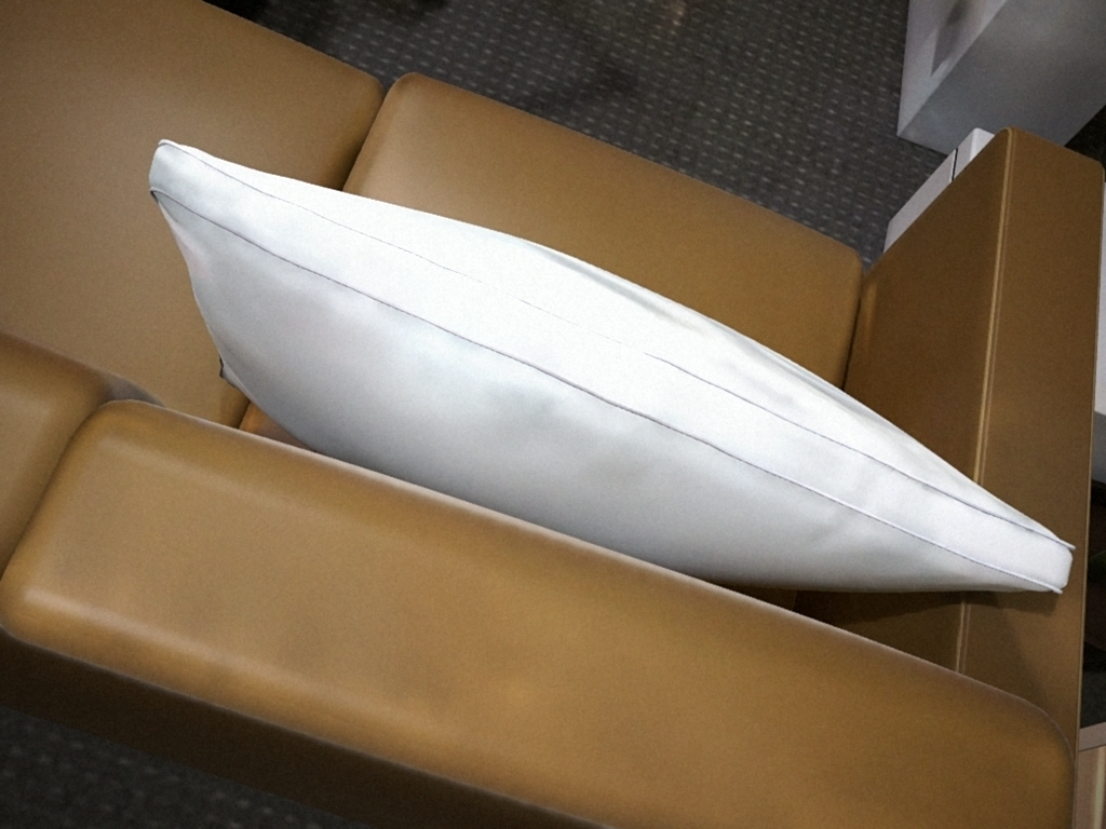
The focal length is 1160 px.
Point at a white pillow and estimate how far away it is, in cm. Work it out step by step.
Position in the image: (737, 431)
Endpoints: (188, 269), (1071, 561)
Span in the image = sqrt((1071 - 188)**2 + (561 - 269)**2) = 930 px
Actual span ~ 61.5 cm
Distance = focal length * actual span / span in the image = 1160 * 61.5 / 930 = 76.7 cm
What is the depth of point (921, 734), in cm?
64.2
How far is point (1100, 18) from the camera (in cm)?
175.6
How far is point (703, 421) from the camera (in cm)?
76.4
